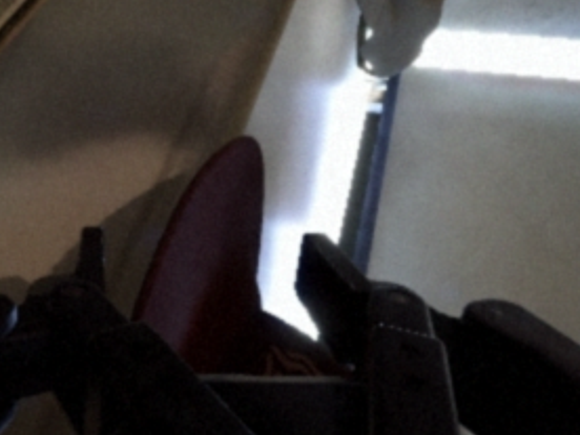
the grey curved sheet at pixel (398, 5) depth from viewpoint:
56.1 centimetres
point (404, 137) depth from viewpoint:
80.9 centimetres
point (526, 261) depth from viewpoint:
68.1 centimetres
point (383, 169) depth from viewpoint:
76.9 centimetres
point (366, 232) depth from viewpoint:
70.3 centimetres
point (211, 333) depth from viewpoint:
19.5 centimetres
